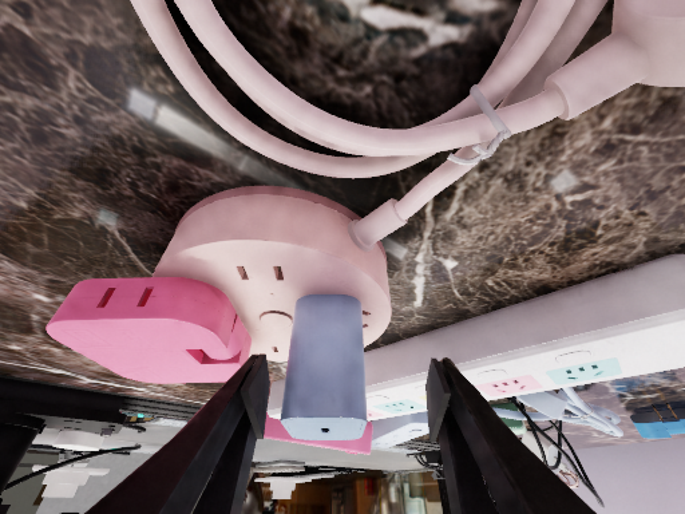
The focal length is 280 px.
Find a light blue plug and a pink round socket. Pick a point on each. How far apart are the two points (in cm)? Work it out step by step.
Light blue plug: at (311, 388), depth ≈ 8.7 cm
Pink round socket: at (325, 256), depth ≈ 9.3 cm
Difference across the image ≈ 4.1 cm
Depth difference = 9.3 − 8.7 = 0.6 cm
Total distance = √(difference across the image² + depth difference²) = √(4.1² + 0.6²) = 4.1 cm
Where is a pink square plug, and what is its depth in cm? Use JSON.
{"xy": [133, 340], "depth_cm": 10.1}
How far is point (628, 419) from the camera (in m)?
0.402
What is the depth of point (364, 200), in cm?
11.2
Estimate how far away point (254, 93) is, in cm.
6.9
